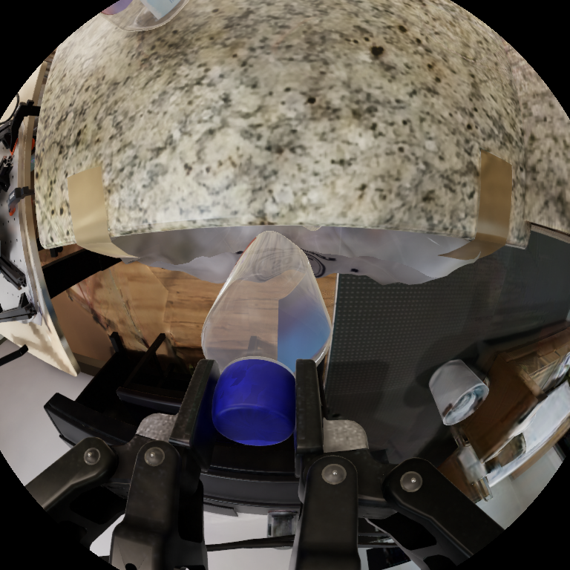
(1) Is the closest approach of the TCP's axis to the bottle near (269, 295) within 1.5 inches? True or false?
Solution: True
(2) How much reach is still needed along the approach axis to get level with the bottle near (269, 295) (inches)?
Solution: 0.9 inches
